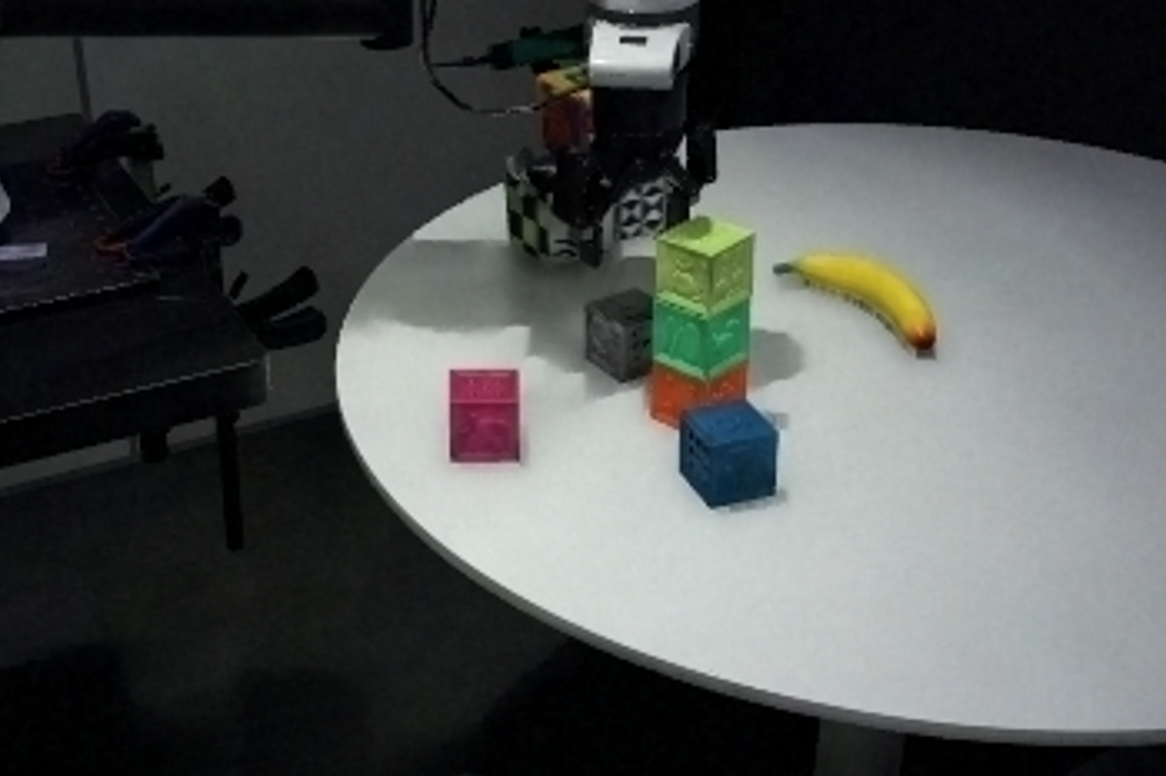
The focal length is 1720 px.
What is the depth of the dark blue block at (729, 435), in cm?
128.6
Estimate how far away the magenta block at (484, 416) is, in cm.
134.6
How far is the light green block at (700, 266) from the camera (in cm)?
130.4
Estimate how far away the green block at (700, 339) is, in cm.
132.2
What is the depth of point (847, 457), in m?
1.30
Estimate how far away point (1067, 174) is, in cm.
176.6
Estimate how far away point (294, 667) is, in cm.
224.3
